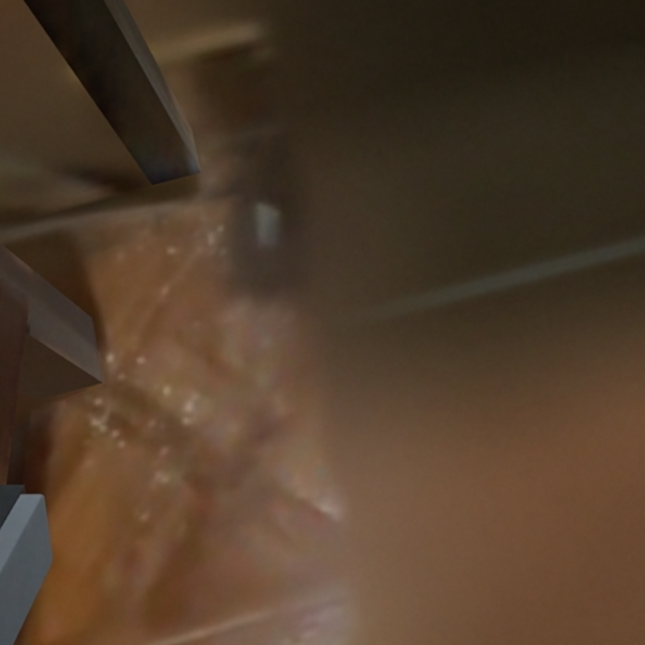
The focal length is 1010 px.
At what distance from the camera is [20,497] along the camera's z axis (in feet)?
0.460

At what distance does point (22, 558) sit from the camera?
0.436 feet

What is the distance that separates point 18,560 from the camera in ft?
0.430

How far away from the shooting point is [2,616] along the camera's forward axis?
126mm

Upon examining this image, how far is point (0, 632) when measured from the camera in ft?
0.411

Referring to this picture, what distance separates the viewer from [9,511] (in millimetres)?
137

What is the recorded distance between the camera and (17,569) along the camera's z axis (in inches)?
5.15
